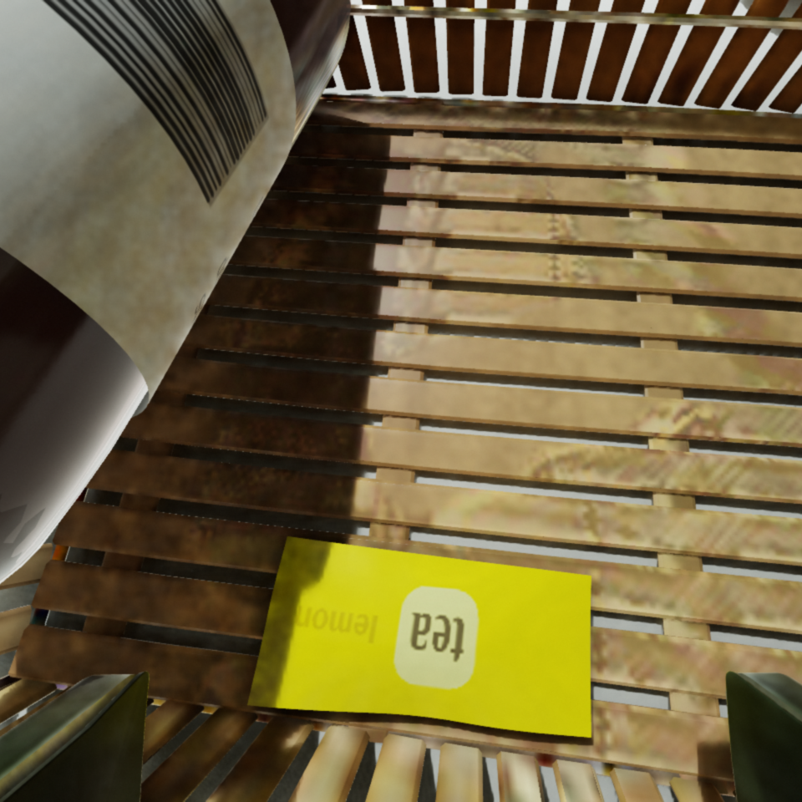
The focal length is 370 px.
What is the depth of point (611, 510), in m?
0.083
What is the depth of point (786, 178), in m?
0.106
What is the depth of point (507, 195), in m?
0.107
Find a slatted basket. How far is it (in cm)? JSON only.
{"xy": [656, 750], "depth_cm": 7.0}
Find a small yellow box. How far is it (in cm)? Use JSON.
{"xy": [539, 659], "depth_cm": 7.0}
